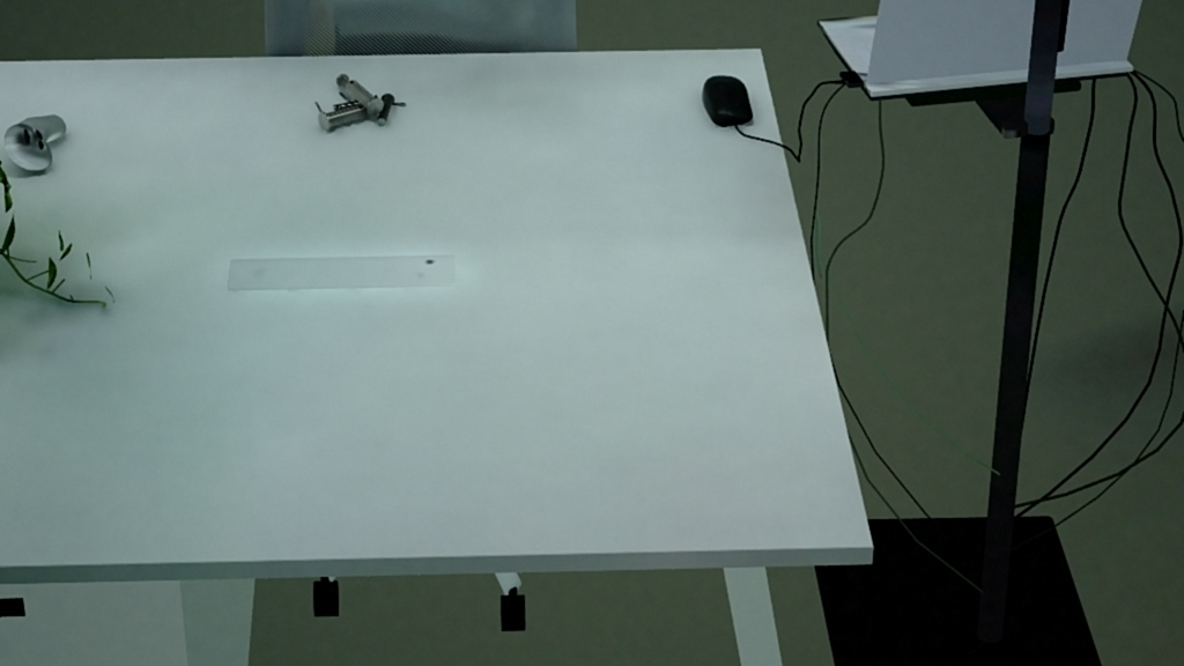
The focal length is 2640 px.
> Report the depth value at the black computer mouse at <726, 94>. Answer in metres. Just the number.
3.75
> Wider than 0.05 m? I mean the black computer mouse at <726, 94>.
Yes
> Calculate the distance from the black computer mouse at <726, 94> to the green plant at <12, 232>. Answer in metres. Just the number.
1.04
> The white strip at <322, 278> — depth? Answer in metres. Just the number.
3.39
